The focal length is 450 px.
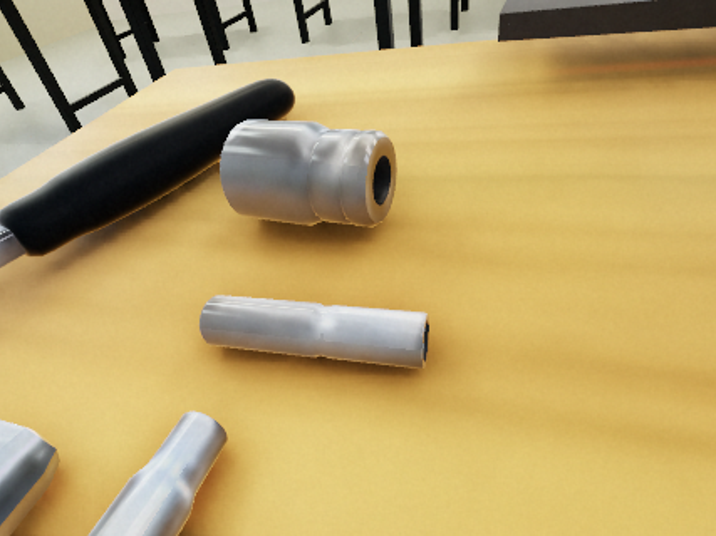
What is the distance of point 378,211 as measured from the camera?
128 mm

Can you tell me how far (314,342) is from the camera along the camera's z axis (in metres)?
0.095

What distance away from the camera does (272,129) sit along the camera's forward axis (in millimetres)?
127

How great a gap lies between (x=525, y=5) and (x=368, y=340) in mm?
173

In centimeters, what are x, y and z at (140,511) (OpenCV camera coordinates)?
(-3.4, 3.8, 6.8)

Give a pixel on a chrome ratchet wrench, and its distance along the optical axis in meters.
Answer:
(59, 213), 0.136 meters

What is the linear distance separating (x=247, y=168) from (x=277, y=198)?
12 mm

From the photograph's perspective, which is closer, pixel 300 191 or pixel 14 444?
pixel 14 444

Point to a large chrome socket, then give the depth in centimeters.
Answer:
(257, 168), 12.5 centimeters

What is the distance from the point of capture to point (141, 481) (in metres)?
0.072

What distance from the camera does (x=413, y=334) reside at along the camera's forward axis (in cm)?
8.9

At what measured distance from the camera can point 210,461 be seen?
80 millimetres

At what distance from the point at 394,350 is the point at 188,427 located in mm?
41

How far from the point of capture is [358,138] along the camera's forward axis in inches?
4.69

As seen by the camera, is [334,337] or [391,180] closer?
[334,337]

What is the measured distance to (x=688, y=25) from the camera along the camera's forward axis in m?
0.171

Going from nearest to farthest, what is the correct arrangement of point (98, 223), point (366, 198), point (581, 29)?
point (366, 198) < point (98, 223) < point (581, 29)

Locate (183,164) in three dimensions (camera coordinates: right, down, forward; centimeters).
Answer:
(-6.4, -3.8, 16.3)

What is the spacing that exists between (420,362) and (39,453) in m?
0.074
